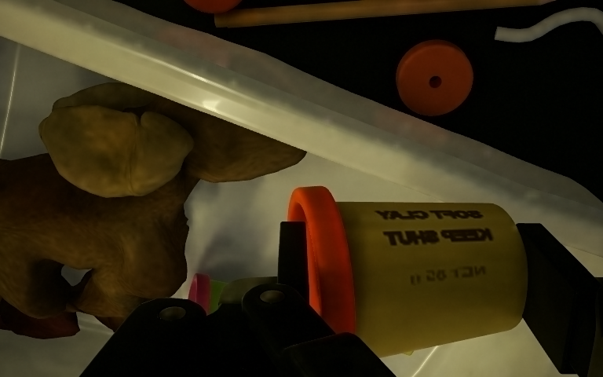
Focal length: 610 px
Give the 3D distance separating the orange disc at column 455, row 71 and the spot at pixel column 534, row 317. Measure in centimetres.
It's about 17.3 cm.
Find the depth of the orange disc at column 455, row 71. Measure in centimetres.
The depth is 29.7 cm.
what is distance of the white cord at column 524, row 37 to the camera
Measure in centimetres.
Roughly 28.8 cm from the viewpoint.
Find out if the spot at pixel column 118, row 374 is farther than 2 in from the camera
Yes.
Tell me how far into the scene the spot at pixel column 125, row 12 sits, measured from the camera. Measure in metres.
The depth is 0.265 m.
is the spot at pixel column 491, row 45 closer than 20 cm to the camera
No.
